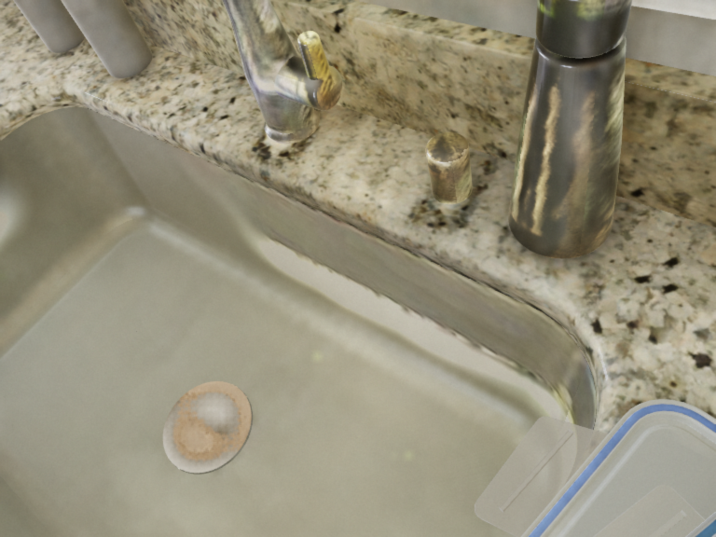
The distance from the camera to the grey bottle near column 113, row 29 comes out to 65.1 centimetres.
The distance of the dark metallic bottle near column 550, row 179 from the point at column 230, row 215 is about 42.5 centimetres.
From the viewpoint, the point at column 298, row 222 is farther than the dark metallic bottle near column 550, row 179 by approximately 21.6 centimetres.
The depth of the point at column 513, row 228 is 44.4 centimetres.
